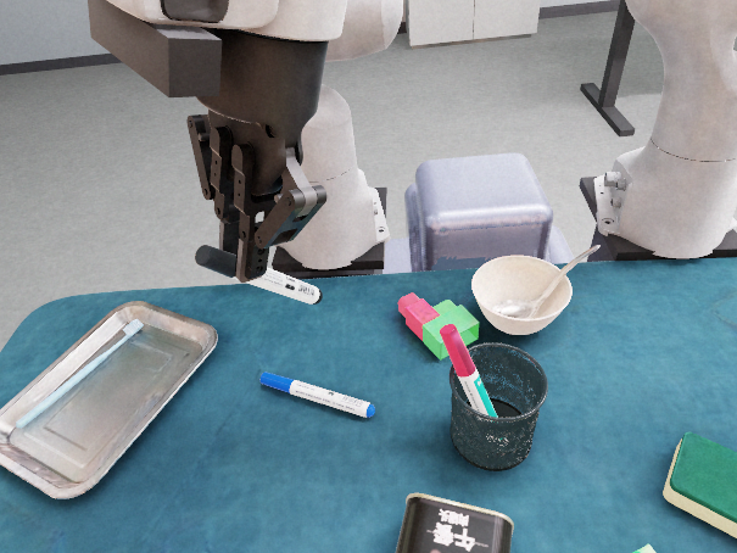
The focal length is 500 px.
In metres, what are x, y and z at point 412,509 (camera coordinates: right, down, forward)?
(0.038, 0.200, 0.431)

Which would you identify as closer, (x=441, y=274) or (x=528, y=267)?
(x=528, y=267)

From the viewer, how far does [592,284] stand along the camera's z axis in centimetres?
68.9

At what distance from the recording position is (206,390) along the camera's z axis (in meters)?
0.612

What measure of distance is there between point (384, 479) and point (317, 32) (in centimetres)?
41.8

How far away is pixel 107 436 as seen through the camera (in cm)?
57.3

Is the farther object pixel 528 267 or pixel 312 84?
pixel 528 267

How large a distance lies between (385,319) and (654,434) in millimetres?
329

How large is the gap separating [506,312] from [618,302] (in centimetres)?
14.7

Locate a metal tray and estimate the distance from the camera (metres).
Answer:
[113,394], 0.618 metres

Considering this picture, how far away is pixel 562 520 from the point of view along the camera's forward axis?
46.5 cm

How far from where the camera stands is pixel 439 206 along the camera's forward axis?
2.652ft

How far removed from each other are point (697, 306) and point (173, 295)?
0.718m

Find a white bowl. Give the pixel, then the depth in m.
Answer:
(508,269), 0.669 m

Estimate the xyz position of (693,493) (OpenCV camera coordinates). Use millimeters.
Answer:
(287, 192, 446)

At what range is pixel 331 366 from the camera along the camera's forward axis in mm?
623

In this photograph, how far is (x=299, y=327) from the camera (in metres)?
0.678

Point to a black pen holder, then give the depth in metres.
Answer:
(523,425), 0.458 metres

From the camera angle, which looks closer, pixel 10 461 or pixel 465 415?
pixel 465 415

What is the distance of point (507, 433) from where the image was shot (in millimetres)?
460

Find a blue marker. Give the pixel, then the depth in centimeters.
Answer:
[358,408], 55.6 centimeters
